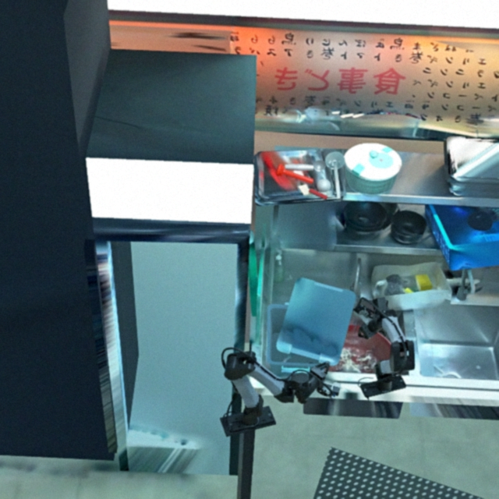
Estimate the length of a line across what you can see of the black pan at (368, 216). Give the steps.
Physical size ≈ 19.1 cm
Edges: (343, 215), (387, 217)
Apparent size = sqrt((387 - 343)^2 + (217 - 215)^2) = 44 px
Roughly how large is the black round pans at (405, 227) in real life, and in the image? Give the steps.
Physical size ≈ 16.8 cm
Edges: (390, 227), (426, 227)
Apparent size = 426 - 390 = 36 px
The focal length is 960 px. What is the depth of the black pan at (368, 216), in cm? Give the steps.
Depth = focal length * physical size / apparent size = 960 * 19.1 / 44 = 416.7 cm
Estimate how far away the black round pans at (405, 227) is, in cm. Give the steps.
Depth = focal length * physical size / apparent size = 960 * 16.8 / 36 = 448.0 cm
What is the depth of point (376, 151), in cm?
401.8
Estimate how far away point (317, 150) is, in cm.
418.1
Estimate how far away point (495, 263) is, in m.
4.201
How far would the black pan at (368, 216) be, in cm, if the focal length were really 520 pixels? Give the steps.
Depth = focal length * physical size / apparent size = 520 * 19.1 / 44 = 225.7 cm
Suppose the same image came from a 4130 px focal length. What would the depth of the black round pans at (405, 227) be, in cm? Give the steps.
Depth = focal length * physical size / apparent size = 4130 * 16.8 / 36 = 1927.3 cm
